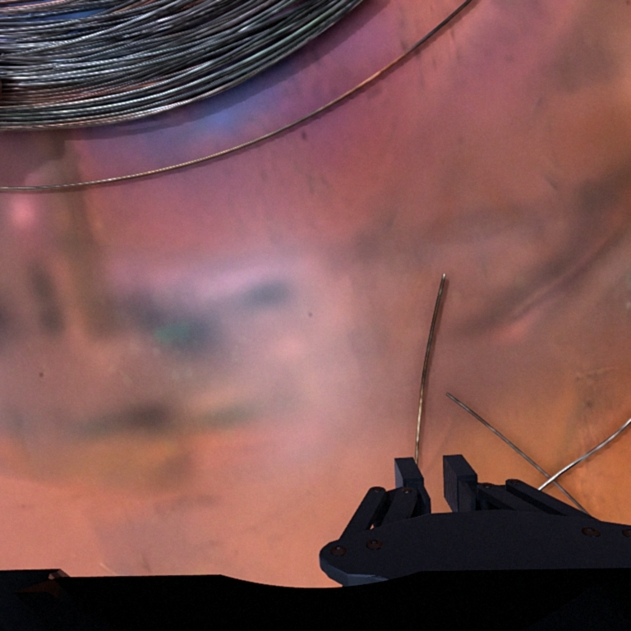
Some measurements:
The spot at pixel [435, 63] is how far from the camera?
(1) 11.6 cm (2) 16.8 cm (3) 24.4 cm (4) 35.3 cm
3
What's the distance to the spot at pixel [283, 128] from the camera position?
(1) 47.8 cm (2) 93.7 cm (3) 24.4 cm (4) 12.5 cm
3
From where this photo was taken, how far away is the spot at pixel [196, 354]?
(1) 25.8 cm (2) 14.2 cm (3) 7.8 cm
1
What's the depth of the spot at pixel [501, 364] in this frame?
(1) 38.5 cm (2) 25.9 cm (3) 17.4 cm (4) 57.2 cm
2
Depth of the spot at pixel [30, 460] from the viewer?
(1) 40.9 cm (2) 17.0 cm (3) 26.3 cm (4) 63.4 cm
3
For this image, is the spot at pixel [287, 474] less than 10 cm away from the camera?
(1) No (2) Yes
1
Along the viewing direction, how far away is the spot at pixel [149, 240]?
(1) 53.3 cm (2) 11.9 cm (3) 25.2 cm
3
